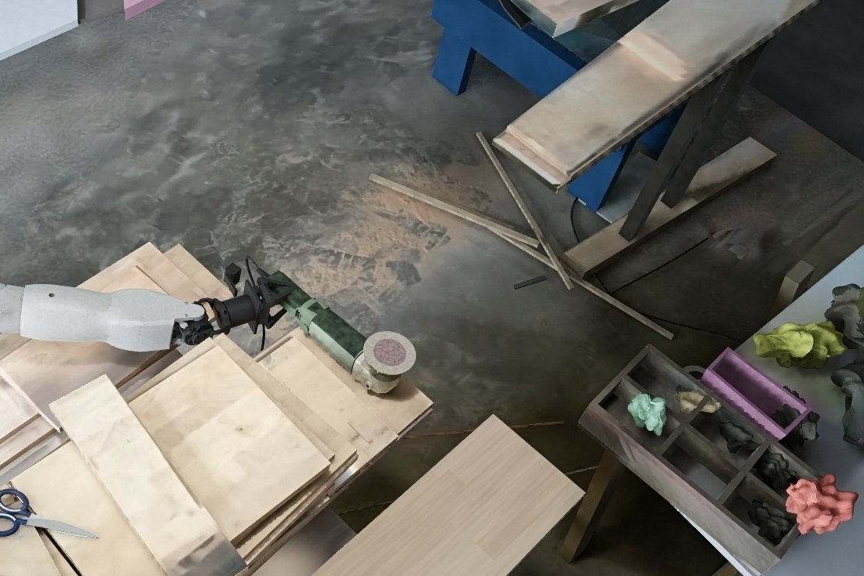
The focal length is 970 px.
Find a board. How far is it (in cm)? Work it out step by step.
Location: (107, 417)
Opposite edges: (118, 508), (175, 468)
Span in the image = sqrt((175 - 118)^2 + (508 - 468)^2) = 70 px
Physical span: about 10.5 cm
Depth = focal length * physical span / span in the image = 970 * 10.5 / 70 = 145.5 cm
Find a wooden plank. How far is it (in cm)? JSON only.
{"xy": [606, 251], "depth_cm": 339.1}
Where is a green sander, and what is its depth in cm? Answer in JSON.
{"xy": [376, 370], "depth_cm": 180.9}
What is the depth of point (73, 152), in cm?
341.9
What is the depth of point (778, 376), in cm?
228.3
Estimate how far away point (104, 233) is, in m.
3.230
